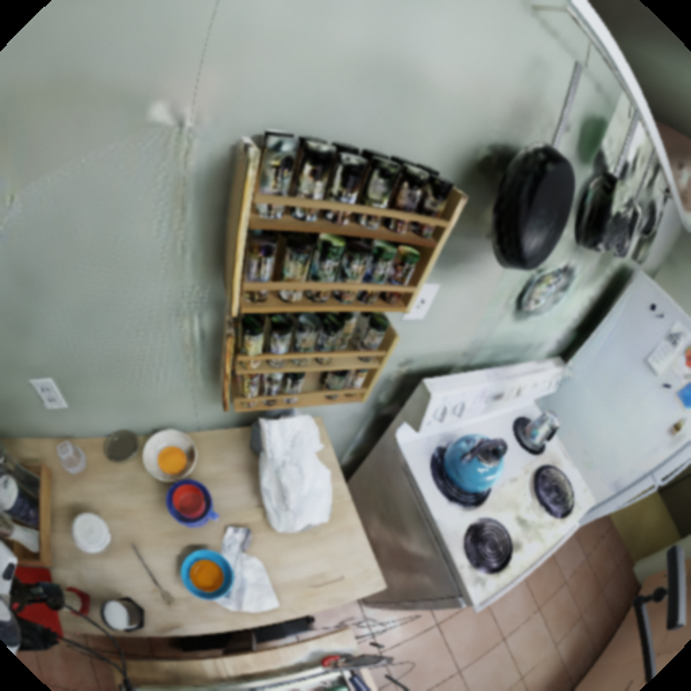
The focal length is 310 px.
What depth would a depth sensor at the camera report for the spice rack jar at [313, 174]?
about 341 millimetres
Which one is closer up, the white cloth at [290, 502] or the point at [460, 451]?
the white cloth at [290, 502]
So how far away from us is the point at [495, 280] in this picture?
about 788 millimetres
